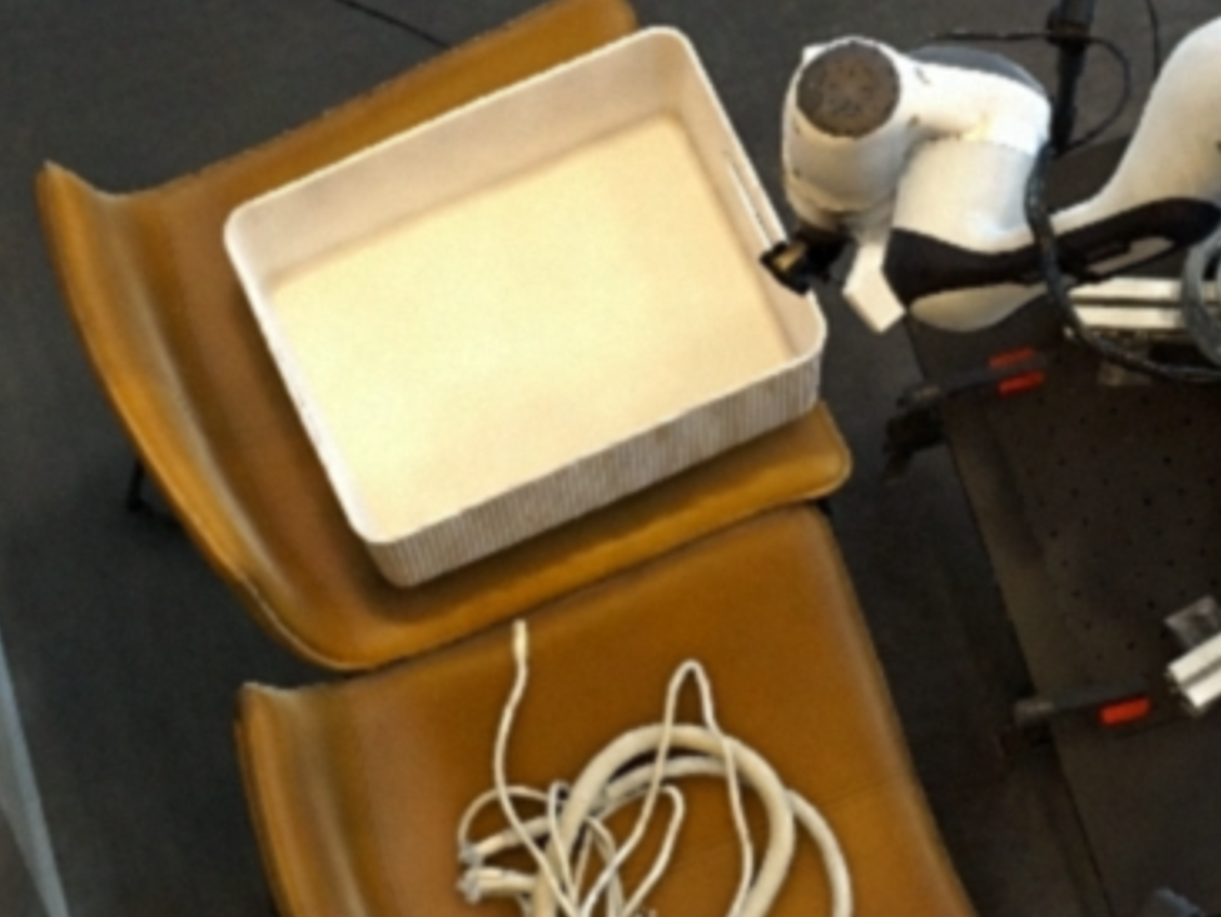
Edge to edge, the white plastic bin spans 1.3 ft.
Measured from the camera, the thick white rope at 747,758 is 14.3 ft away.
